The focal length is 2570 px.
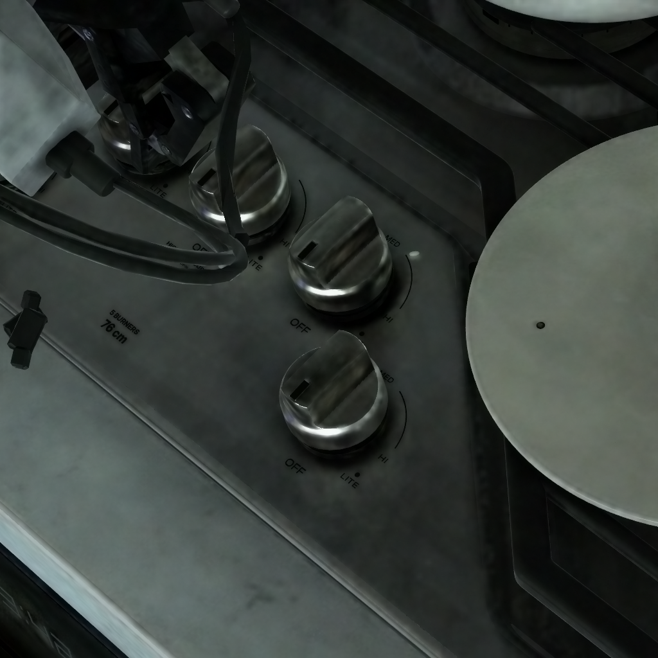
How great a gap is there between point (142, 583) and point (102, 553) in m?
0.02

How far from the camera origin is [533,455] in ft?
3.23

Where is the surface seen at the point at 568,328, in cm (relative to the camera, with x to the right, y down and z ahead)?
(9.5, 0.0, 101.8)

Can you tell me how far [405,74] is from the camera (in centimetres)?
121.3

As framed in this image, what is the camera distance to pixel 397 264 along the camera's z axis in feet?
3.61

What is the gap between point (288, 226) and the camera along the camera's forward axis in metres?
1.12

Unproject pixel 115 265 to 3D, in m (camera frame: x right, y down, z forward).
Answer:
(-0.060, -0.018, 0.717)

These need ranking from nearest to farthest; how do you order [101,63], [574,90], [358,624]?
1. [101,63]
2. [358,624]
3. [574,90]

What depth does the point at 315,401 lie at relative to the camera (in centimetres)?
102.4

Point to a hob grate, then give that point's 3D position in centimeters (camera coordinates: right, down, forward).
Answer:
(486, 174), at (6.6, -6.5, 108.6)

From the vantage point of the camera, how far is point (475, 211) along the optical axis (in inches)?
45.61

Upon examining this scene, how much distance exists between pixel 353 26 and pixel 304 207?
0.14m

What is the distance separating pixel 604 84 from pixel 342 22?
0.14 m

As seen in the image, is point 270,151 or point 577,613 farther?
point 270,151

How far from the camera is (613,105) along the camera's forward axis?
118.3cm

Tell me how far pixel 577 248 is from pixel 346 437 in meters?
0.12

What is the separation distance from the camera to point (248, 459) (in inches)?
41.80

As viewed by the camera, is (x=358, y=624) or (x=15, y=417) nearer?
(x=358, y=624)
